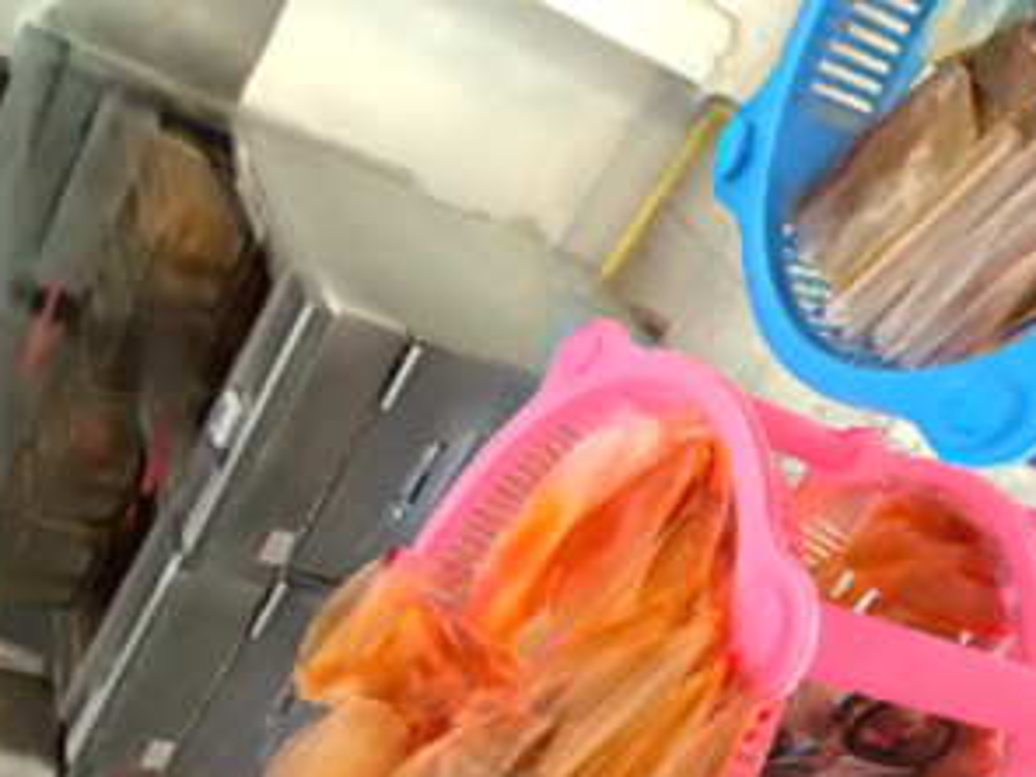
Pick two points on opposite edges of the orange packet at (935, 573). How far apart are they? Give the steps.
Physical size ≈ 4.4 cm
Opposite edges: (908, 615), (971, 521)
Size in pixels = √((971 - 908)² + (615 - 521)²) = 113 px
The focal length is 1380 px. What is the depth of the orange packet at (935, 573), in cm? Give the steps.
Distance from the camera = focal length · physical size / size in pixels = 1380 · 4.4 / 113 = 53.7 cm
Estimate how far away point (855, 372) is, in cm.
39.2
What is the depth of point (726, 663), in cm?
38.9
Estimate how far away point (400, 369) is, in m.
1.77
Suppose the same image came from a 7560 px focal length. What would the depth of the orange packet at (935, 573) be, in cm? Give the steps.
Distance from the camera = focal length · physical size / size in pixels = 7560 · 4.4 / 113 = 294.4 cm
